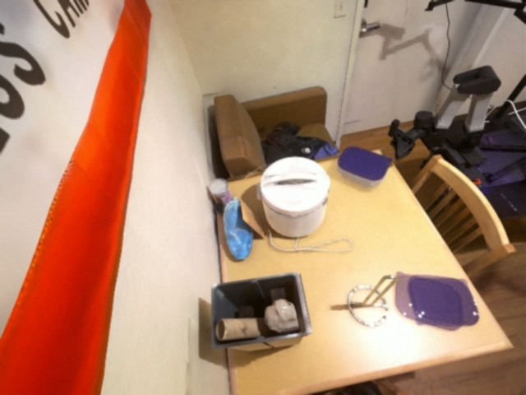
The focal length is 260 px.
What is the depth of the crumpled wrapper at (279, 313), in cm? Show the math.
True size ~ 7.9 cm
Endpoints: (277, 300), (284, 333)
Apparent size = sqrt((284 - 277)**2 + (333 - 300)**2) = 34 px
Distance = focal length * true size / apparent size = 260 * 7.9 / 34 = 60.4 cm
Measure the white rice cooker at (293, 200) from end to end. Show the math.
True size ~ 32.0 cm
Endpoints: (293, 157), (293, 236)
Apparent size = 236 - 157 = 79 px
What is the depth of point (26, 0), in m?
0.32
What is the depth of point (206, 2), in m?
1.33
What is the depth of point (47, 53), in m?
0.34
